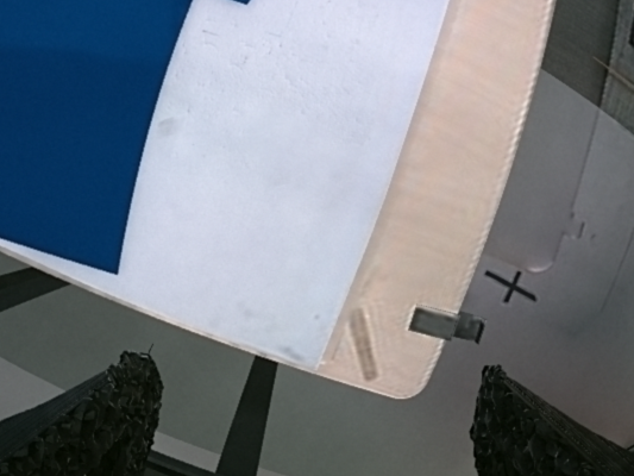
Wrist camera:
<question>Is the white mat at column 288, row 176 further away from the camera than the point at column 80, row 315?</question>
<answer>nope</answer>
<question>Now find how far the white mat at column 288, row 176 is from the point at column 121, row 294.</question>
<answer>~6.8 inches</answer>
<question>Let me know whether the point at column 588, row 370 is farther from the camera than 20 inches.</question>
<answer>yep</answer>
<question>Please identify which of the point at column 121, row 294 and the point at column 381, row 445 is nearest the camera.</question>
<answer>the point at column 121, row 294</answer>
